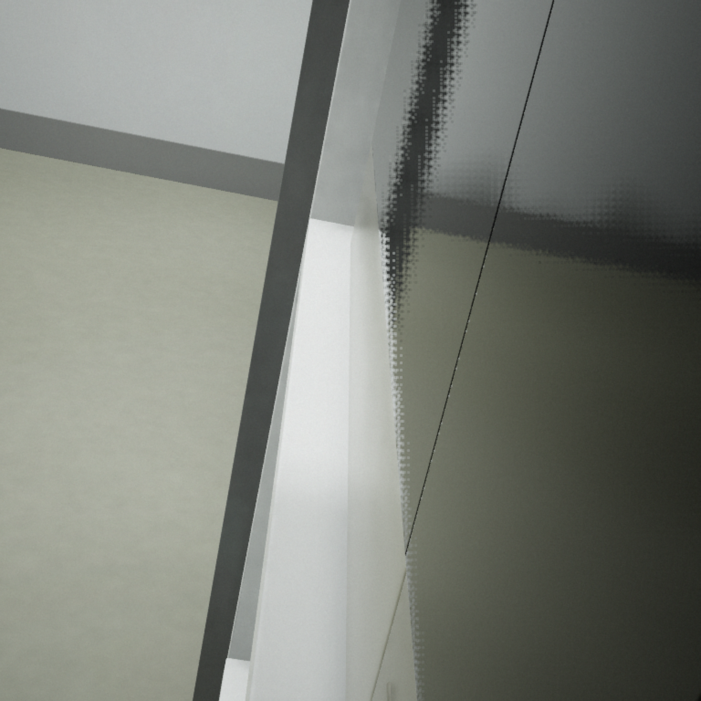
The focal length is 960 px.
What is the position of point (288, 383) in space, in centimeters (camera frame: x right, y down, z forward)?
(-2.6, 1.4, 40.6)

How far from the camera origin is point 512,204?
14.4cm

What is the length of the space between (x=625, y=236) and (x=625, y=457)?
0.023 metres

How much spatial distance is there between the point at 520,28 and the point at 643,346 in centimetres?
9.7

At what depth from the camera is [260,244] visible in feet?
7.091

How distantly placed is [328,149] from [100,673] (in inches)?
22.57

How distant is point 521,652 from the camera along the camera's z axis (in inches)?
3.97

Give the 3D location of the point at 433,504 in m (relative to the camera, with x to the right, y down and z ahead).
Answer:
(0.014, 0.026, 0.164)

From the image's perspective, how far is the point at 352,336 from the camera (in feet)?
1.379

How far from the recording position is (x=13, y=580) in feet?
3.298

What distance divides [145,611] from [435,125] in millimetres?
851

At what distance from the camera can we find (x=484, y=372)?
14.3 centimetres

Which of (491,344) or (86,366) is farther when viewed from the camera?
(86,366)

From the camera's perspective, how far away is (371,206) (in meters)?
0.453

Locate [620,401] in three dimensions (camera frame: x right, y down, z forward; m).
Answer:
(0.024, 0.005, 0.086)

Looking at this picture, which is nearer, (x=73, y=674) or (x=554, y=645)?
(x=554, y=645)

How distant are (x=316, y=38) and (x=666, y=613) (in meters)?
0.582

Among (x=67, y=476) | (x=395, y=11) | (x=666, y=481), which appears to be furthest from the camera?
(x=67, y=476)

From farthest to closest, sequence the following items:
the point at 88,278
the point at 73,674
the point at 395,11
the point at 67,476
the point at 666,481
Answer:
1. the point at 88,278
2. the point at 67,476
3. the point at 73,674
4. the point at 395,11
5. the point at 666,481

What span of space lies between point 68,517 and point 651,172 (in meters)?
1.113

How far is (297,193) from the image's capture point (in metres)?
0.648

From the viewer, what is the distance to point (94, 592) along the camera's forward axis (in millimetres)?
1012

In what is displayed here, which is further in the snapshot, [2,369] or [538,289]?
[2,369]
